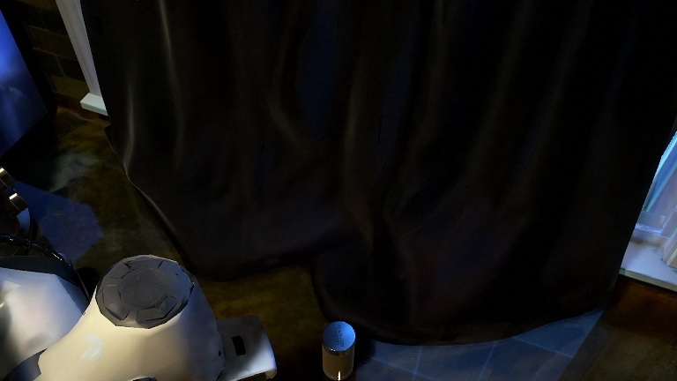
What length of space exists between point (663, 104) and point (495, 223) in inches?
10.58

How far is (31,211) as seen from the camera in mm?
1065

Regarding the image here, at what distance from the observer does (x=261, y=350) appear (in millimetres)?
613

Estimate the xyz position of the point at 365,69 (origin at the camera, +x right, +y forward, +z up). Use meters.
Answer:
(0.035, 0.829, 0.158)

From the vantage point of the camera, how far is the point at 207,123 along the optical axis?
0.977 metres

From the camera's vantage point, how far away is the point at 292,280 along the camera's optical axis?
3.234 ft

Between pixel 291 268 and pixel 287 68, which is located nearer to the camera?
pixel 287 68

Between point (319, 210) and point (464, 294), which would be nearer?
point (464, 294)

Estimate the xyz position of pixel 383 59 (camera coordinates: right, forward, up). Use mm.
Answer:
(55, 791, 163)

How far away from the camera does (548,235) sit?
2.928 feet

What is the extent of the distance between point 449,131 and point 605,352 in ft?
1.308

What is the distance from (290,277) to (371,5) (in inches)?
16.98

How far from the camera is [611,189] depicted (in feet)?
2.598

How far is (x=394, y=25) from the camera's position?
75.7cm

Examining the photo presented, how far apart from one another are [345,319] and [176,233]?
11.94 inches

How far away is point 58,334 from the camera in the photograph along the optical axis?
0.496 meters

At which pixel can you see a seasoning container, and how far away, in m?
[344,363], 0.842 m

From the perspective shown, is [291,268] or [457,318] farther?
[291,268]
